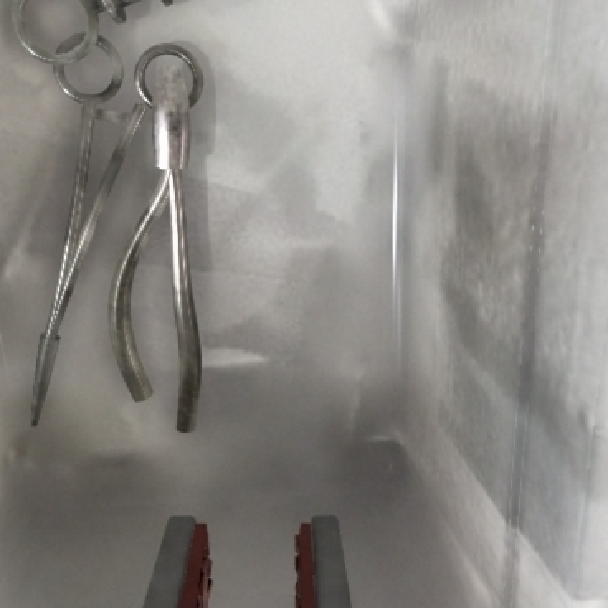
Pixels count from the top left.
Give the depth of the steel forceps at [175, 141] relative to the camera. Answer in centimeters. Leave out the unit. 19.1
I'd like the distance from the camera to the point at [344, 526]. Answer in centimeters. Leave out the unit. 25.4
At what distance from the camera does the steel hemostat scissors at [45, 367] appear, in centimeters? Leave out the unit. 22.9
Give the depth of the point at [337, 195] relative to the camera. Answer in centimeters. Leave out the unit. 21.8
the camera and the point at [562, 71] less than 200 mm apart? yep
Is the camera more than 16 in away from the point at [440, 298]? nope
